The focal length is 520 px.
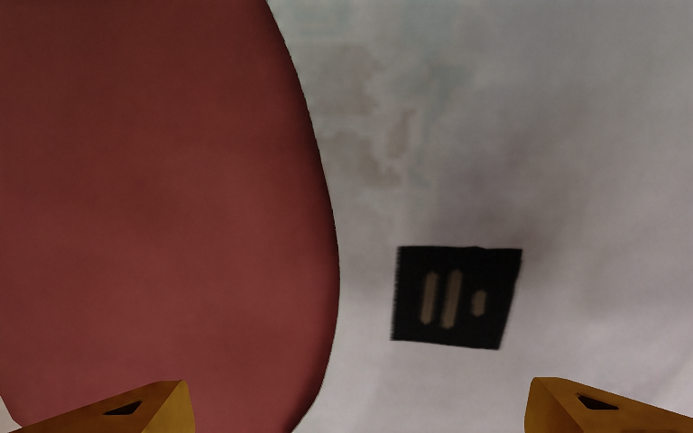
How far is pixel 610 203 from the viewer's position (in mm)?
99

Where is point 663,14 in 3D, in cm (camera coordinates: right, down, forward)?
(5.0, -3.2, 8.1)

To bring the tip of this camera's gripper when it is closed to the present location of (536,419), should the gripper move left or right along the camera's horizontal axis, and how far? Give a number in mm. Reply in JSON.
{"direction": "right", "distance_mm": 31}

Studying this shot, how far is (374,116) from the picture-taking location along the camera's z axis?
88mm

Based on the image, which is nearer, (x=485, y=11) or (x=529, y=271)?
(x=485, y=11)

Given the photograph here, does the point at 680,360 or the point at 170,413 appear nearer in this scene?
the point at 170,413

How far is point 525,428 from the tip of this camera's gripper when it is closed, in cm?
3.2

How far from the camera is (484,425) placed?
5.62 inches

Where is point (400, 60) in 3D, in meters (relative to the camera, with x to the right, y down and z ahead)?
(0.009, -0.025, 0.083)

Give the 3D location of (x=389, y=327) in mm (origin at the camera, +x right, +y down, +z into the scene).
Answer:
(10, 26, 122)

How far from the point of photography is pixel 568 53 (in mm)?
84

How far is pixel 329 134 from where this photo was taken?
90mm

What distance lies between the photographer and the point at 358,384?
13.9 centimetres

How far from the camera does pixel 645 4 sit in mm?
80

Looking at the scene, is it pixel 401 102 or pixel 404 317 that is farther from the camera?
pixel 404 317

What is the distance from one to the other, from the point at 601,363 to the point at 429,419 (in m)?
0.049

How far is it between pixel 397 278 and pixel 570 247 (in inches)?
1.40

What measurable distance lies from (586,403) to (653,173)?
4.4cm

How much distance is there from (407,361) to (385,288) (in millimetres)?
27

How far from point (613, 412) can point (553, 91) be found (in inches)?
2.03

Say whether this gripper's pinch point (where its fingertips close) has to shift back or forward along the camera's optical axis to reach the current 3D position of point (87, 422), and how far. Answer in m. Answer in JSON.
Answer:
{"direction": "back", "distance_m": 0.020}

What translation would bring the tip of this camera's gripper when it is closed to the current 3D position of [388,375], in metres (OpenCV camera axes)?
(0.008, 0.009, 0.040)

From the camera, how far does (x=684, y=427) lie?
2.87 inches

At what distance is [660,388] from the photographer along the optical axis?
13.0 centimetres
